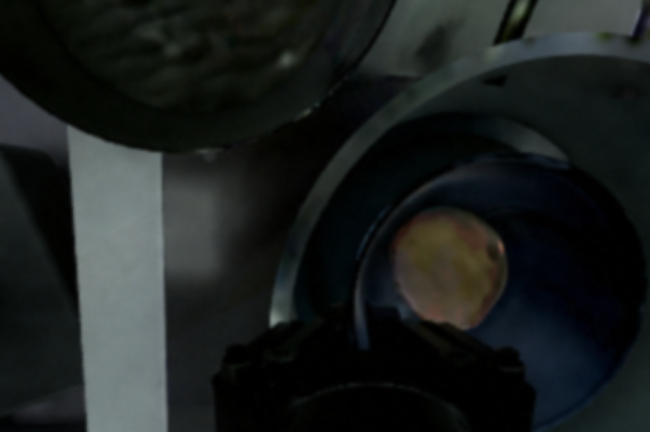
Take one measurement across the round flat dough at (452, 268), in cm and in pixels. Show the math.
Actual span ~ 8.8 cm
Opposite edges: (407, 222), (491, 307)
Span in the image = sqrt((491 - 407)**2 + (307 - 222)**2) = 120 px
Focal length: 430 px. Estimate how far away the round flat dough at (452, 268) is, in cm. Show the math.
Depth = focal length * actual span / span in the image = 430 * 8.8 / 120 = 31.5 cm
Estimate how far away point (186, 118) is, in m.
0.342
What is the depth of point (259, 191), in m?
0.383
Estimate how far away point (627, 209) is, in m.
0.282
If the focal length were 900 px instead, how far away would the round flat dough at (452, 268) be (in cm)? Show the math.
Depth = focal length * actual span / span in the image = 900 * 8.8 / 120 = 66.0 cm
